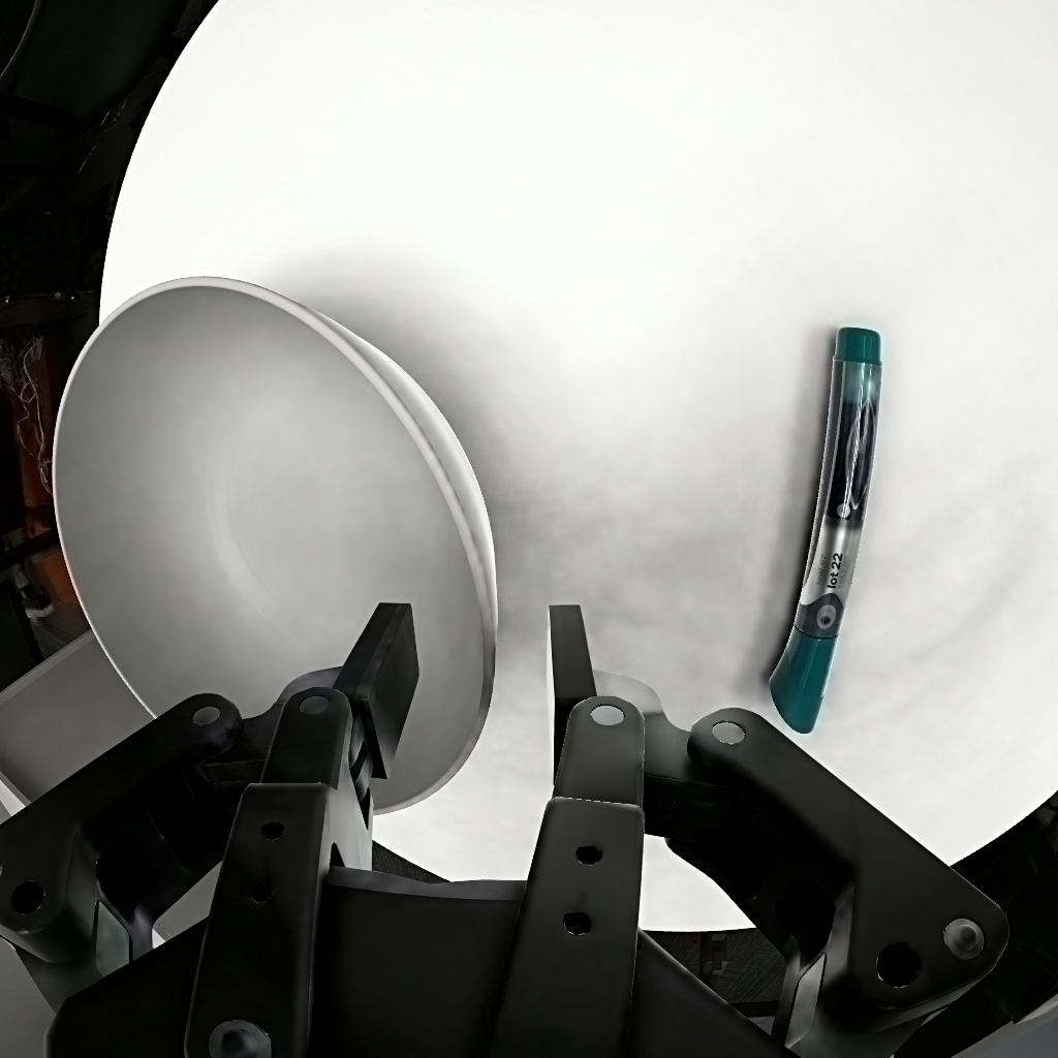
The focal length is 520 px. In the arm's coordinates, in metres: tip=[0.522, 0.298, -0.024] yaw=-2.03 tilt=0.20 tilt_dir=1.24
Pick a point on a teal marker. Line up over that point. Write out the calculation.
Teal marker: pixel (838, 556)
Where the gripper would land: (493, 615)
Error right in the picture ~ 0.099 m
Error up in the picture ~ 0.012 m
Picture right, in the arm's axes = (cos(yaw), sin(yaw)) = (cos(-2.03), sin(-2.03)) = (-0.443, -0.896)
Picture up, in the arm's axes = (-sin(yaw), cos(yaw)) = (0.896, -0.443)
Move = error right * picture right + error up * picture up = 0.099 * (-0.443, -0.896) + 0.012 * (0.896, -0.443) = (-0.033, -0.094) m
Goal = tip + move = (0.522, 0.298) + (-0.033, -0.094) = (0.489, 0.204) m
Length of the move = sqrt((-0.033)**2 + (-0.094)**2) = 0.100 m
Lined up before the move (within 0.02 m)? 0.100 >= 0.02, so no
